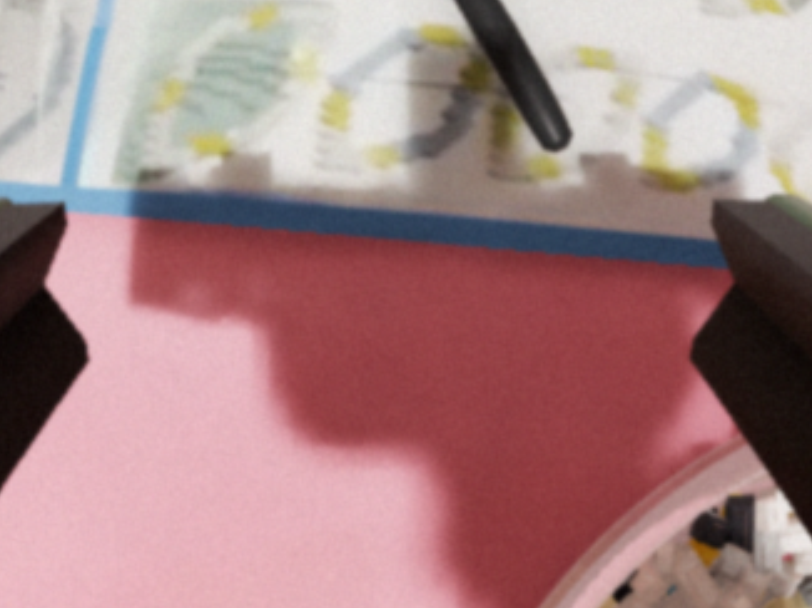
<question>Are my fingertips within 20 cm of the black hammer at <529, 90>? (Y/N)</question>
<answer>Y</answer>
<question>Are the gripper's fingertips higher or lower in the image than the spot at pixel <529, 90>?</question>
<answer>lower</answer>
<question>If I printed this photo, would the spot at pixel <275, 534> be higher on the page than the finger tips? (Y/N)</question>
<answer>N</answer>
